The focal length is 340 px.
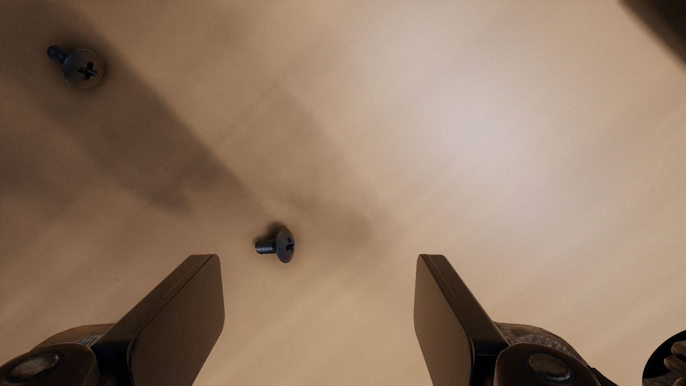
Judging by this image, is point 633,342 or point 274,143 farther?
point 633,342

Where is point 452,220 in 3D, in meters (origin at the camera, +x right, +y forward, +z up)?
(0.048, 0.149, -0.012)

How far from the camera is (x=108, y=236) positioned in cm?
15.2

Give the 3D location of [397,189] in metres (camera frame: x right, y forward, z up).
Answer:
(0.024, 0.146, 0.002)

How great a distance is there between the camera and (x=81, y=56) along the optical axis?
12.4 cm

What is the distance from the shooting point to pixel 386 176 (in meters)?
0.145

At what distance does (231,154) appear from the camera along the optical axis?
14.3 centimetres

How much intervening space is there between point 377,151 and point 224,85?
68 millimetres

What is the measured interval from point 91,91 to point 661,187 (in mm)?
243

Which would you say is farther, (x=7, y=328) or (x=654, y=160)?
(x=7, y=328)

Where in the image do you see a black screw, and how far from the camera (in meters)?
(77,71), 0.126 meters

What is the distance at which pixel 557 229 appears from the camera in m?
0.150

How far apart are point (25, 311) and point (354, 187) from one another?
0.552ft

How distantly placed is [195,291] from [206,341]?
1.4 cm

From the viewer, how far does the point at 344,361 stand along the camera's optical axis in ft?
0.547

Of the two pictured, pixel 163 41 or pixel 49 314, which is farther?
pixel 49 314

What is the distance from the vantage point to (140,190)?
0.483ft

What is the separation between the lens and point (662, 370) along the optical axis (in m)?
0.207
